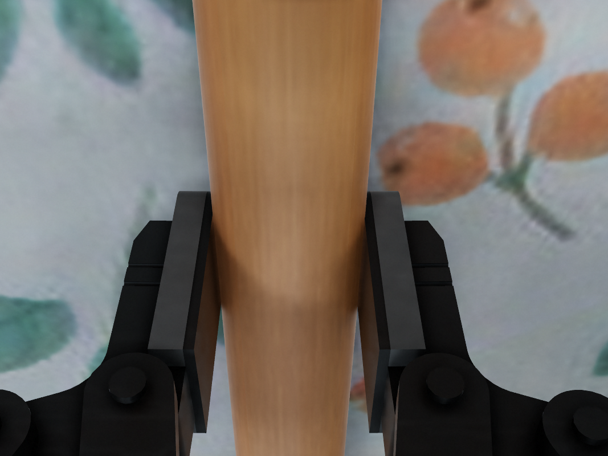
A string stretched from the spot at (190, 1) to the spot at (214, 282) would measure 2 inches.
A string stretched from the spot at (258, 202) to the spot at (586, 122) would measure 3 inches.
A string stretched from the spot at (545, 167) to the spot at (570, 37) would measure 1 inch.
The estimated depth of the spot at (214, 282) from the camera is 5 inches.
The spot at (545, 167) lies at roughly 6 inches from the camera.
